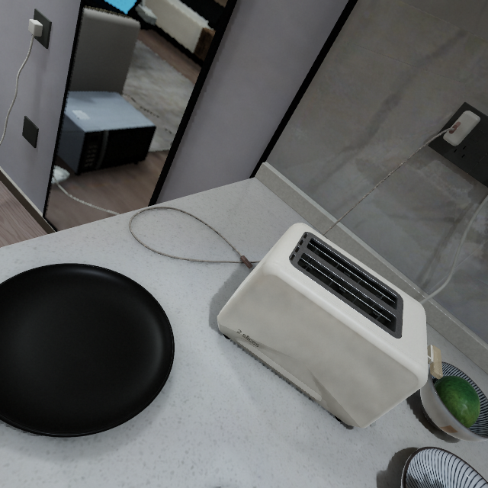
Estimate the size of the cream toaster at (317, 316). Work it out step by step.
Actual span ~ 21.4 cm
Opposite edges: (253, 269), (417, 390)
Apparent span = sqrt((417 - 253)**2 + (390 - 269)**2) = 204 px
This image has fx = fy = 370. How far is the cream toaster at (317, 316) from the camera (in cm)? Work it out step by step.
Depth = focal length * actual span / apparent span = 370 * 21.4 / 204 = 38.8 cm
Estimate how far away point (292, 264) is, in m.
0.40
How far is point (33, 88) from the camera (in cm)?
134.8
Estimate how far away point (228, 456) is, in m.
0.39
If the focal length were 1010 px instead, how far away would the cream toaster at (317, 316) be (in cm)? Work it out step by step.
Depth = focal length * actual span / apparent span = 1010 * 21.4 / 204 = 106.0 cm
